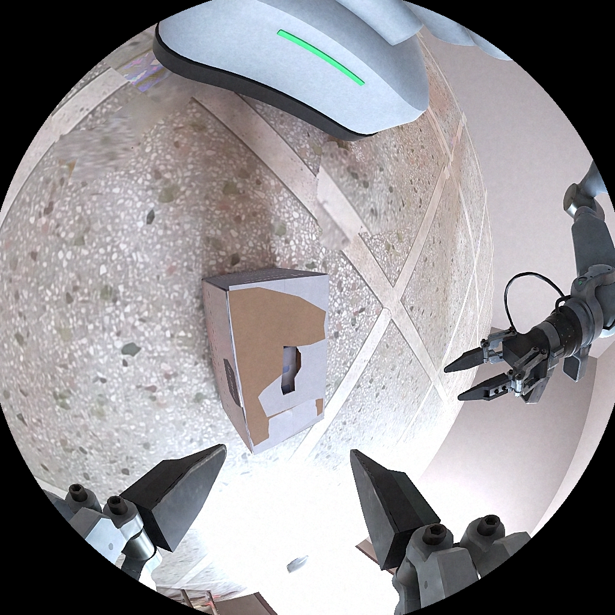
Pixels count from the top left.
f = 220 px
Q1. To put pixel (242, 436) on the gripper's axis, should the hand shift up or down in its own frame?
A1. down

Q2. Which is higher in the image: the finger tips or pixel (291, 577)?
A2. the finger tips

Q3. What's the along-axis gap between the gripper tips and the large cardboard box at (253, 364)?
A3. about 19.0 cm

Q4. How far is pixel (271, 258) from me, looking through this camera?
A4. about 43.5 cm

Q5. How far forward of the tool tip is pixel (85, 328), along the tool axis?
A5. about 14.6 cm

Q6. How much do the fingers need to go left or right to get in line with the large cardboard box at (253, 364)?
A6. left 6.2 cm

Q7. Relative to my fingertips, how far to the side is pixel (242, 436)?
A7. left 10.2 cm

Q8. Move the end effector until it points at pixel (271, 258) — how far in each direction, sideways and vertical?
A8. left 6.3 cm, up 20.7 cm

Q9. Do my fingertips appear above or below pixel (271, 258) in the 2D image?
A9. below

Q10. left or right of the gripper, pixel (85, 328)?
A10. left

